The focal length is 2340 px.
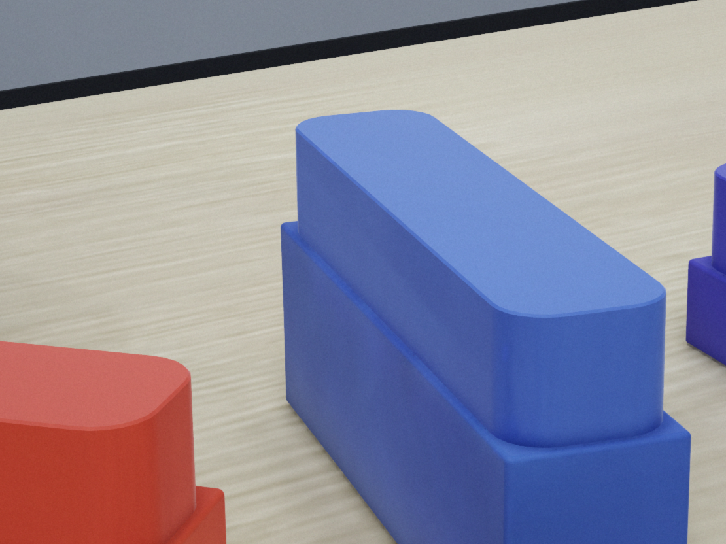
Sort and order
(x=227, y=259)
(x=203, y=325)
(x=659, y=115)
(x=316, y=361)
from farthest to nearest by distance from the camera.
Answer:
1. (x=659, y=115)
2. (x=227, y=259)
3. (x=203, y=325)
4. (x=316, y=361)

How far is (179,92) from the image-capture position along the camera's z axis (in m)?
0.727

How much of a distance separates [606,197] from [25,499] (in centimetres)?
31.7

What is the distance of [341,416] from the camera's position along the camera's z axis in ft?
1.442

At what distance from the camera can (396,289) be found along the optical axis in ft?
1.317

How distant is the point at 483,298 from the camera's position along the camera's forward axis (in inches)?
14.14

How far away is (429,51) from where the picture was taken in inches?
30.42

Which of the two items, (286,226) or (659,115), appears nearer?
(286,226)

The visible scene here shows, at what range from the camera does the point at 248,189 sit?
625 mm

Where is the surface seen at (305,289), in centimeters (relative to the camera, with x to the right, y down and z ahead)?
(-1.1, 0.3, 45.4)

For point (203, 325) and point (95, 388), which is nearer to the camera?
point (95, 388)

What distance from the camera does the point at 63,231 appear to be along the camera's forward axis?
0.593 m

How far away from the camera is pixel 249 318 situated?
0.529 meters

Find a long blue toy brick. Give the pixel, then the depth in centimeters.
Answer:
(484, 314), 35.9 centimeters

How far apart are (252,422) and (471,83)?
282mm

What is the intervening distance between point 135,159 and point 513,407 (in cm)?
31.5

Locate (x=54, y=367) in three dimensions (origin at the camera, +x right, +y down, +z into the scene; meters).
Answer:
(-0.044, 0.014, 0.336)

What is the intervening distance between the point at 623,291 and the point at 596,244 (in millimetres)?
24
